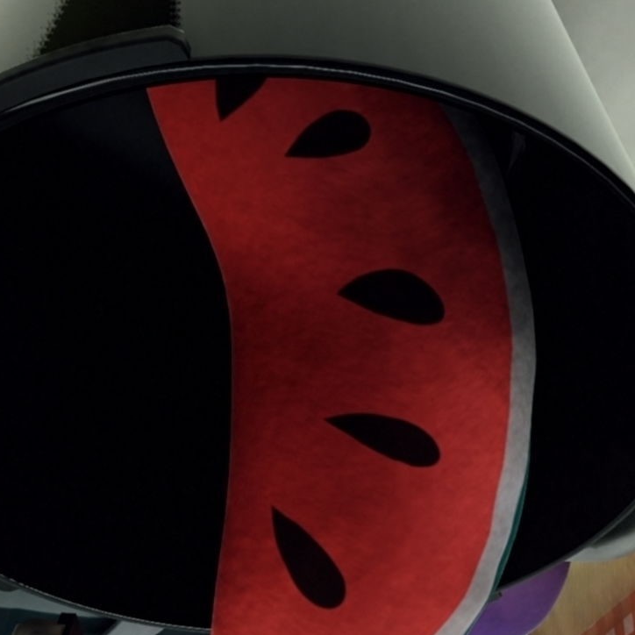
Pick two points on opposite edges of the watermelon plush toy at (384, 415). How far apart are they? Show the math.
Real size ≈ 4.5 cm
Opposite edges: (230, 428), (532, 403)
Apparent size = √((532 - 230)² + (428 - 403)²) = 303 px
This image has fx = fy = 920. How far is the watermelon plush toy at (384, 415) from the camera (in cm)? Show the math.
Depth = focal length × real size / apparent size = 920 × 4.5 / 303 = 13.7 cm
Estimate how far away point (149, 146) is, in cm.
17.9
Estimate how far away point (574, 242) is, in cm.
16.8
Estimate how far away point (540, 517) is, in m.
0.159
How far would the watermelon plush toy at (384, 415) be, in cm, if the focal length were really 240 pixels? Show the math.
Depth = focal length × real size / apparent size = 240 × 4.5 / 303 = 3.6 cm
